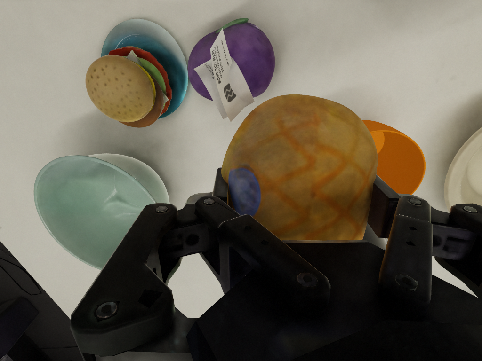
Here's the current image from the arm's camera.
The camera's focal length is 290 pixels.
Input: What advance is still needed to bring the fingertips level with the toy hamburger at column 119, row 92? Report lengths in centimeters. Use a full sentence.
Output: The approach depth from the fingertips to the toy hamburger at column 119, row 92 is about 12.8 centimeters.
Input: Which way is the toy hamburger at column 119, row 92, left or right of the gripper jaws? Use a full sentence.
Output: Horizontally, the toy hamburger at column 119, row 92 is offset from the gripper to the left.
